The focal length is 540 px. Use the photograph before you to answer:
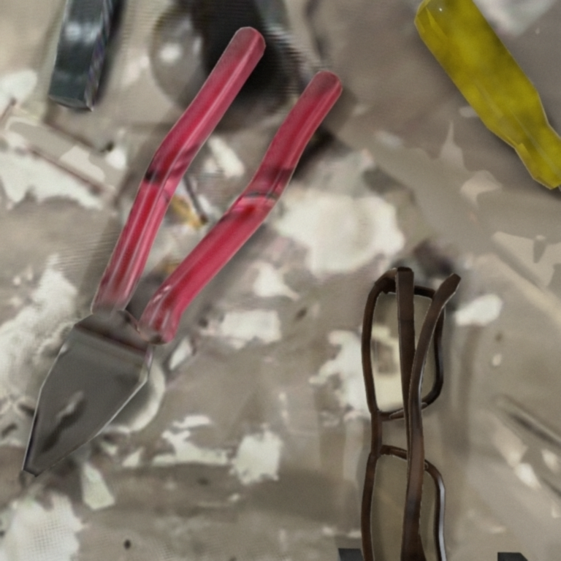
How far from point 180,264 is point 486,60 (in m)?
0.152

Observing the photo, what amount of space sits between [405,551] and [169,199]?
0.171m

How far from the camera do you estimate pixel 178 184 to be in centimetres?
23.9

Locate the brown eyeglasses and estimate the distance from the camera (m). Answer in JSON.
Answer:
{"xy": [402, 388], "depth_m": 0.210}

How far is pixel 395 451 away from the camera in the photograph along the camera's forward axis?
0.747 feet

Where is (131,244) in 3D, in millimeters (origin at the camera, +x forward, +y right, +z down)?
(227, -63, -15)

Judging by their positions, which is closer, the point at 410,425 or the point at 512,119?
the point at 410,425

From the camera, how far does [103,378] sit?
0.227 metres

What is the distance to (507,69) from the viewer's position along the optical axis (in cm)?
22.0

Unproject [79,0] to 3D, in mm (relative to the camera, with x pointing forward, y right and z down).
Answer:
(234, -87, -122)

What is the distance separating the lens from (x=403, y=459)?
8.89 inches

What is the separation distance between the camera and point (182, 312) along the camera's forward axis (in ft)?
0.760

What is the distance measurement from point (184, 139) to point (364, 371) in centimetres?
12.6

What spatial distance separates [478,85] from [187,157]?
126mm

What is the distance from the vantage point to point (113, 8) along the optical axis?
0.247m

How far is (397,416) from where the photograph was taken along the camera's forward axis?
8.95 inches

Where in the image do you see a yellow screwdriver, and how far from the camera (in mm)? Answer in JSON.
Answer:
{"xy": [472, 40], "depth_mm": 221}

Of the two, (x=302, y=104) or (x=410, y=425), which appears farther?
(x=302, y=104)

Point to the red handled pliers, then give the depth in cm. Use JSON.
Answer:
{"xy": [95, 396], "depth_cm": 22.7}
